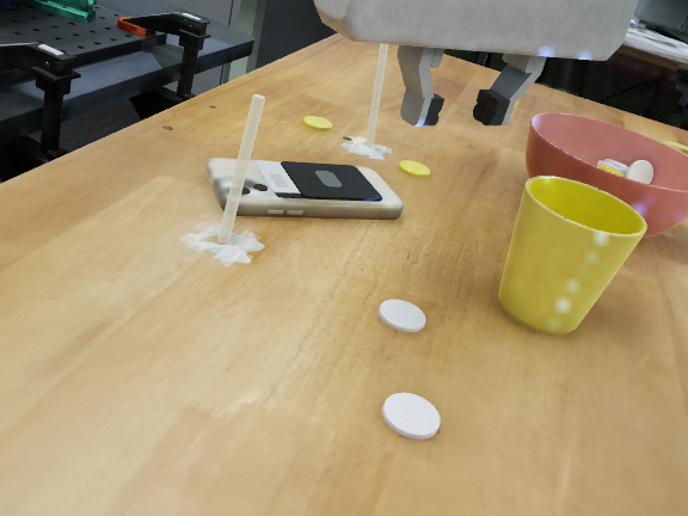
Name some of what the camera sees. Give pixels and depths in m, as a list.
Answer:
- smartphone (274, 182): 0.509 m
- yellow cup (577, 262): 0.405 m
- stick (378, 94): 0.635 m
- white disc (404, 411): 0.342 m

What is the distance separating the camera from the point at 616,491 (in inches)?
13.14

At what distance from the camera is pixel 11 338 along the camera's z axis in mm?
326

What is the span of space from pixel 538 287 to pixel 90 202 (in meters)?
0.293

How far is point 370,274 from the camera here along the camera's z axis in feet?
1.499

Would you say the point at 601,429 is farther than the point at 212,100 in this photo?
No

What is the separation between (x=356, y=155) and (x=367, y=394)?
327 millimetres

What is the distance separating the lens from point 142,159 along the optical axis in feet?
1.713

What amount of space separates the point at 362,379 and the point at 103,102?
1.322 feet

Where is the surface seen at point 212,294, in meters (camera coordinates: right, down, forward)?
(-0.076, 0.021, 0.395)

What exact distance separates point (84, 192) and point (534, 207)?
29.2 cm

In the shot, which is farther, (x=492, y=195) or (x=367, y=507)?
(x=492, y=195)

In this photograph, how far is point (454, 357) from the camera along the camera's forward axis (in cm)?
39.8

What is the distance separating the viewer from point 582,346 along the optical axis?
1.446 ft

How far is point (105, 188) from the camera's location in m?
0.471

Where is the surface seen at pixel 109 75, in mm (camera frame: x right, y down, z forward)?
(-219, -170, 642)

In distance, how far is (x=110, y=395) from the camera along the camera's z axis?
1.016 feet

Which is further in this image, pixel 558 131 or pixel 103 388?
pixel 558 131
